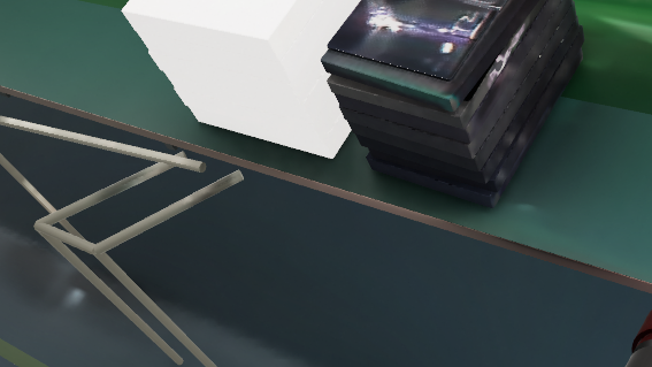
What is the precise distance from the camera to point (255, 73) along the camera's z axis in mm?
1693

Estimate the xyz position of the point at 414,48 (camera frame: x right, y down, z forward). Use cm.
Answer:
(14.6, -22.2, 148.3)

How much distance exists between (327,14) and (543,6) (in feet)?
1.303

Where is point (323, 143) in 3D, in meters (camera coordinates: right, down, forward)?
(-0.005, -0.081, 1.790)

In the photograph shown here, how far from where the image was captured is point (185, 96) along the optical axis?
6.387ft

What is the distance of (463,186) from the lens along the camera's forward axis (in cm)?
163.0

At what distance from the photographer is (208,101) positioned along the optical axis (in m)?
1.908

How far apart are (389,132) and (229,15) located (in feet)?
1.203

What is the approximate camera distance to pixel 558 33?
1631mm

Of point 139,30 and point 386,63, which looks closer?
point 386,63

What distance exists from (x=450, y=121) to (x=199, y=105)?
691 millimetres

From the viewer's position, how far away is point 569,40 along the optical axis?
1681mm

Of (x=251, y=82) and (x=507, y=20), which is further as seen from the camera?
(x=251, y=82)

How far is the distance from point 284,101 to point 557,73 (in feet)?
1.689

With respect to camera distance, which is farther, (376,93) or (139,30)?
(139,30)

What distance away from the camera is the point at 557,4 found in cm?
159.3

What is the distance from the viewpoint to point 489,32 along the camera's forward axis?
1460 millimetres
